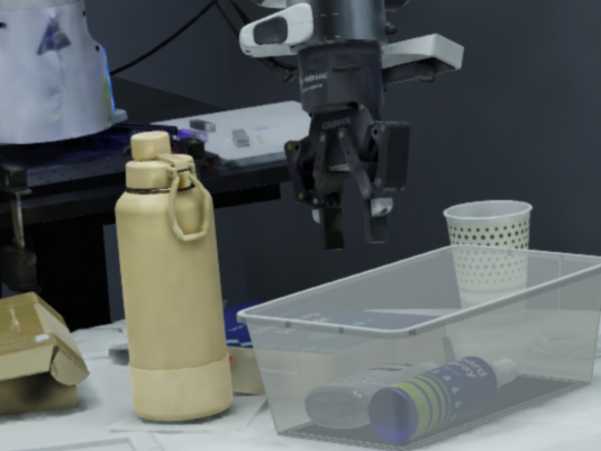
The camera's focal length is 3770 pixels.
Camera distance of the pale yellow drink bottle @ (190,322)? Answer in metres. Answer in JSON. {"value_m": 3.44}
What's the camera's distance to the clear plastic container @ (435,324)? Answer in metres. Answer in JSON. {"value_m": 3.28}
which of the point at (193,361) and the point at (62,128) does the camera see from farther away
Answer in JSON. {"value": "point at (62,128)"}
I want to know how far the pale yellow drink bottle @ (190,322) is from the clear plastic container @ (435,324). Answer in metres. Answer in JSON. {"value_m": 0.27}
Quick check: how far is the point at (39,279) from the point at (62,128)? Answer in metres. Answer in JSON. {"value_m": 0.16}
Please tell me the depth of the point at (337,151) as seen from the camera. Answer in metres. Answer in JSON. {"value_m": 3.35}
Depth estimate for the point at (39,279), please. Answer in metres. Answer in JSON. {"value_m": 3.99}
